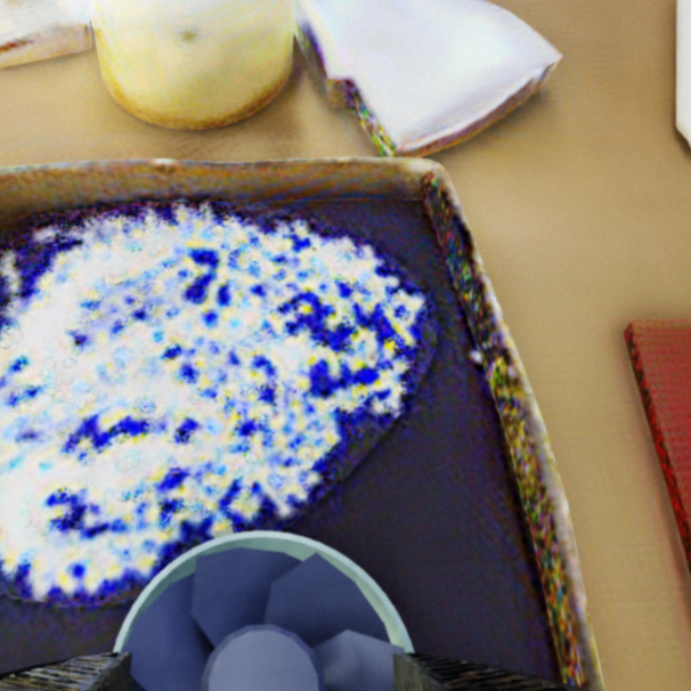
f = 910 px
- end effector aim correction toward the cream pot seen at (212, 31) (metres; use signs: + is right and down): (-0.014, -0.160)
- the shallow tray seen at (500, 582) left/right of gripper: right
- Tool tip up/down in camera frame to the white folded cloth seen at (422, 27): up
